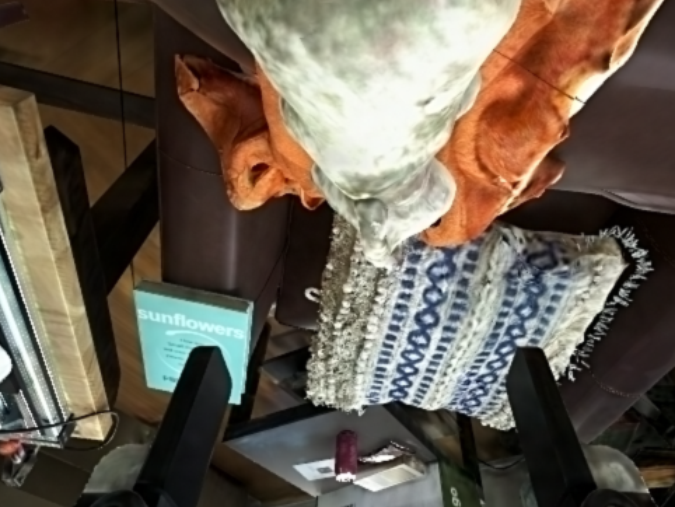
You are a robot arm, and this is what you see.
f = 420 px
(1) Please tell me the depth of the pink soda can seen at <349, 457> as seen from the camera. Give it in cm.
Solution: 124.3
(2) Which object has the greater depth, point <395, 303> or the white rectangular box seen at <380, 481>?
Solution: white rectangular box seen at <380, 481>
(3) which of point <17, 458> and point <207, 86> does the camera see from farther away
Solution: point <17, 458>
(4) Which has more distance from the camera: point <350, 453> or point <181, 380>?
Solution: point <350, 453>
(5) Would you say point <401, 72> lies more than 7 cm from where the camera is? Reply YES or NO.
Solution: YES
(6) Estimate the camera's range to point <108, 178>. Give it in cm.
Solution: 131.9
